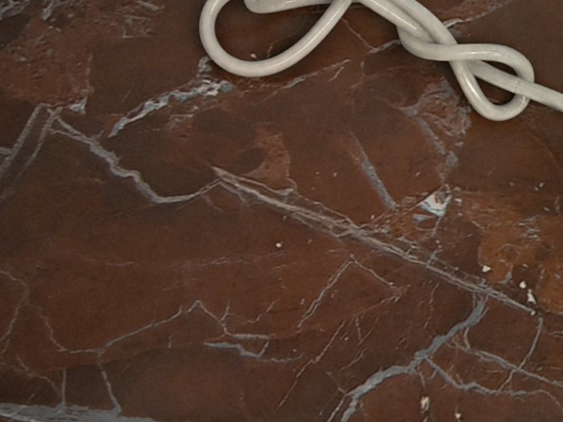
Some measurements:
Query: As seen in the photo, which lies farther from the camera: the point at column 100, row 68 or the point at column 125, row 418?
Result: Of the point at column 100, row 68 and the point at column 125, row 418, the more remote from the camera is the point at column 100, row 68.
Query: Depth of the point at column 391, row 286 from the viewer?
Result: The camera sees the point at column 391, row 286 at a depth of 27.1 centimetres.
Query: How far is the point at column 306, row 152 from me, looking through this camera?
Result: The point at column 306, row 152 appears at a camera distance of 28.8 centimetres.
Query: I'd like to know the distance between the point at column 125, row 418 and the point at column 100, row 68.
Result: From the point at column 125, row 418 to the point at column 100, row 68 it is 14.8 centimetres.
Query: I'd like to know the distance between the point at column 391, row 286 and the point at column 376, row 261.
Result: The segment joining the point at column 391, row 286 and the point at column 376, row 261 has a length of 1.2 centimetres.
Query: What's the camera depth reading for the point at column 144, row 198?
Result: The point at column 144, row 198 is at a depth of 28.7 centimetres.
Query: Let me know the depth of the point at column 376, row 261.
Result: The z-distance from the camera to the point at column 376, row 261 is 27.4 centimetres.
Query: Give me the direct distance from the point at column 306, row 152 to the point at column 543, row 212.
Result: The straight-line distance between the point at column 306, row 152 and the point at column 543, row 212 is 10.0 centimetres.
